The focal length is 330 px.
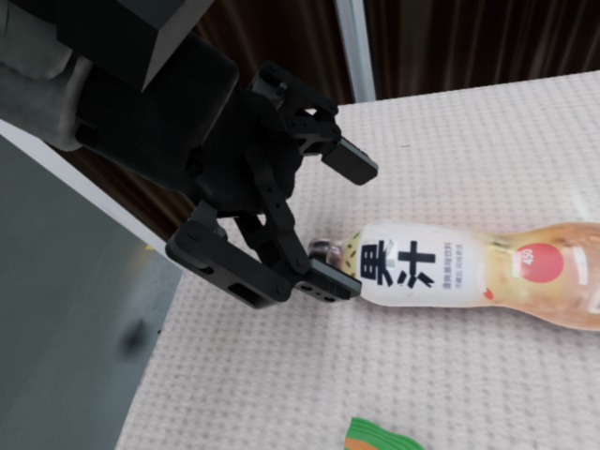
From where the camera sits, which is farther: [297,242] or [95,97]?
[297,242]

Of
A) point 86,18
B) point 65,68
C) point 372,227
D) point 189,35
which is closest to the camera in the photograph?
point 86,18

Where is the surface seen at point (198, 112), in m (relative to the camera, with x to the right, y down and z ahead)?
(-0.043, -0.048, 0.140)

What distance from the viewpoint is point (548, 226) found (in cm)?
21.0

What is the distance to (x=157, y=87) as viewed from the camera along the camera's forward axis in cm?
13.4

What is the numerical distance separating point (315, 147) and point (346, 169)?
28 millimetres

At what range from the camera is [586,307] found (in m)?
0.183

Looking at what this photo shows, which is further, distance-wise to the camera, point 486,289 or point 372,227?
point 372,227

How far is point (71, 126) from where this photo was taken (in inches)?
5.69

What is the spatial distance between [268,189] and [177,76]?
0.209 ft

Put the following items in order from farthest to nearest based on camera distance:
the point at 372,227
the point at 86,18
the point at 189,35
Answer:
the point at 372,227, the point at 189,35, the point at 86,18

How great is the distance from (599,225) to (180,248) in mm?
235

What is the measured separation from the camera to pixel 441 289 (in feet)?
0.701

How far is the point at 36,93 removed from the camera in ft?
0.402

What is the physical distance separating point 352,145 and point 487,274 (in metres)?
0.120

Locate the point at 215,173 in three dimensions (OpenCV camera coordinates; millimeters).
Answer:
(-41, -25, 159)

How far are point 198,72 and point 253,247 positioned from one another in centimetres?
9.0

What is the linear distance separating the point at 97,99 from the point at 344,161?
0.151 meters

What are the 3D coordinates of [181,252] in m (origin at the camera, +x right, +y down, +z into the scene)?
(-0.052, 0.012, 0.146)

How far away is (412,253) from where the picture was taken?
0.715 feet

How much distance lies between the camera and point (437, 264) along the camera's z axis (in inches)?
8.35

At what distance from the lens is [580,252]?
185 millimetres

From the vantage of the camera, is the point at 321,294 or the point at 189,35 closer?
the point at 189,35
